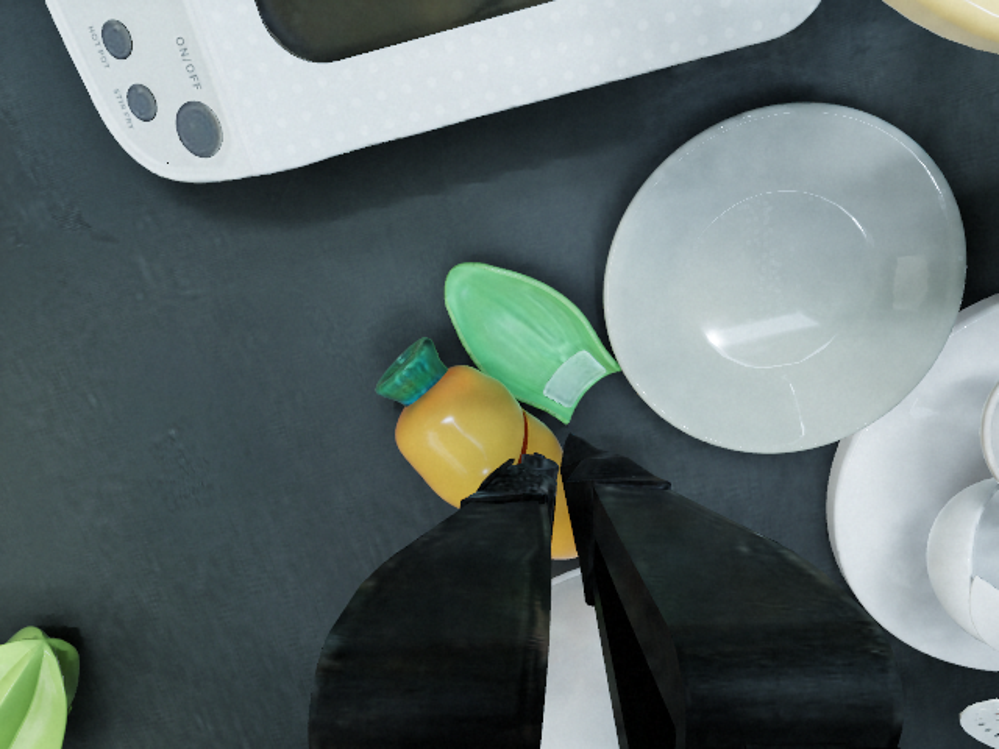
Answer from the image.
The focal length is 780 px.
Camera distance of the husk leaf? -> 237 millimetres
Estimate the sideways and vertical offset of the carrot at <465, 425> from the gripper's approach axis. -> 21 millimetres left / 31 millimetres down
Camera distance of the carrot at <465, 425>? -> 212 millimetres
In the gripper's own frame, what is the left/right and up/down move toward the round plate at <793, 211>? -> 70 millimetres right / 16 millimetres up
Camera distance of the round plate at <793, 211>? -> 220 millimetres
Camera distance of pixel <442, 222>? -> 227 millimetres
